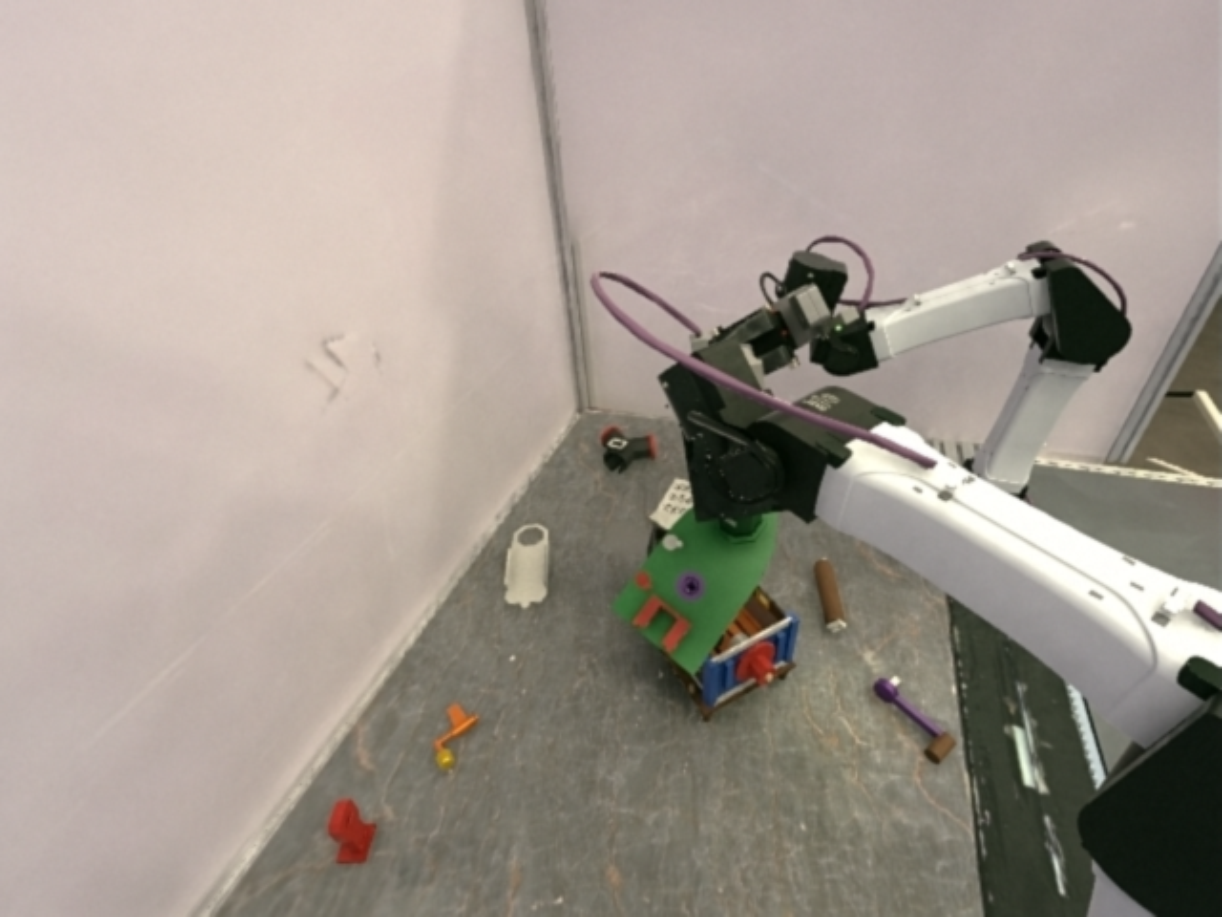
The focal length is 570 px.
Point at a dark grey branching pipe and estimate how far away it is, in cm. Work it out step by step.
Location: (636, 447)
Endpoints: (607, 449), (654, 449)
Apparent size = 654 - 607 = 47 px
True size ≈ 9.5 cm
Depth = focal length × true size / apparent size = 570 × 9.5 / 47 = 115.2 cm
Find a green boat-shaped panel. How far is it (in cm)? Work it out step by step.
Location: (715, 564)
Endpoints: (662, 540), (744, 601)
Apparent size = √((744 - 662)² + (601 - 540)²) = 102 px
True size ≈ 10.9 cm
Depth = focal length × true size / apparent size = 570 × 10.9 / 102 = 60.9 cm
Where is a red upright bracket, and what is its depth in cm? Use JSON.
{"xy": [356, 843], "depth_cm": 59.4}
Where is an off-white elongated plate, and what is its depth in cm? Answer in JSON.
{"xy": [533, 566], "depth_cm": 92.4}
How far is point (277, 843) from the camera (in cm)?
62.4
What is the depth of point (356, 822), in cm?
59.7
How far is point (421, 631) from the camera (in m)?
0.860
